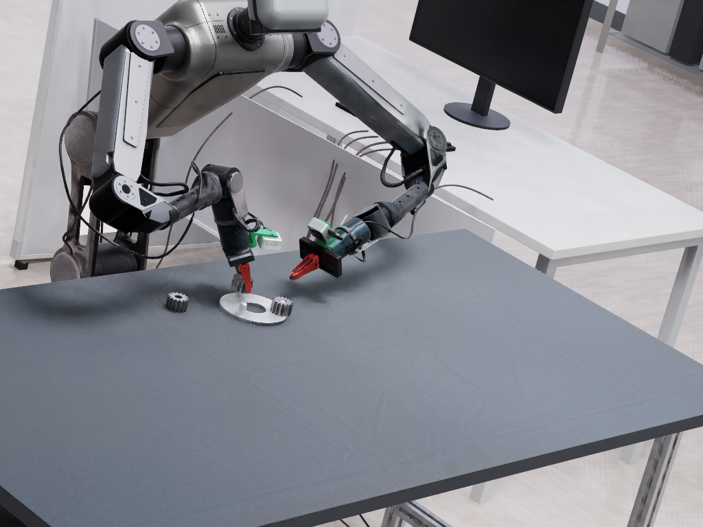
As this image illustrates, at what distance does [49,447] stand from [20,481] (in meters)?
0.141

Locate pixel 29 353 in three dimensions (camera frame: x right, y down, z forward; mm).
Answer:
(-579, 163, 4041)

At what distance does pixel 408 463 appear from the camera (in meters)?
3.989

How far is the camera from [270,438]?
3.954m

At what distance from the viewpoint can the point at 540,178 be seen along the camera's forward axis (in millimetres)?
6157

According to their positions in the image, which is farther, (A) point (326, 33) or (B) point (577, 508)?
(B) point (577, 508)

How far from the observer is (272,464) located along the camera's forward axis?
3859mm

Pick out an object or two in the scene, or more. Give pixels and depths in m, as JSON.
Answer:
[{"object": "silver carrier plate", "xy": [235, 307], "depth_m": 4.442}]

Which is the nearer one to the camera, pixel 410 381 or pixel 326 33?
pixel 410 381

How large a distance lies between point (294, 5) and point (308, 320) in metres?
0.628

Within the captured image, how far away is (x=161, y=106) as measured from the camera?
4561 mm

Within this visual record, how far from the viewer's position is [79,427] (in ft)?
12.532

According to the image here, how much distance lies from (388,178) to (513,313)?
0.987m

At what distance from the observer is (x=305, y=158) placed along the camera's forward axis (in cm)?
589.0

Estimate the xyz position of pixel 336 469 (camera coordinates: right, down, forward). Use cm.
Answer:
(-2.6, 35.9, 390.0)

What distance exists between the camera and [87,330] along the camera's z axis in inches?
165.10

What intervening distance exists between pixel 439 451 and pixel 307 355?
0.393 m

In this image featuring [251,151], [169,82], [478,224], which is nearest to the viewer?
[169,82]
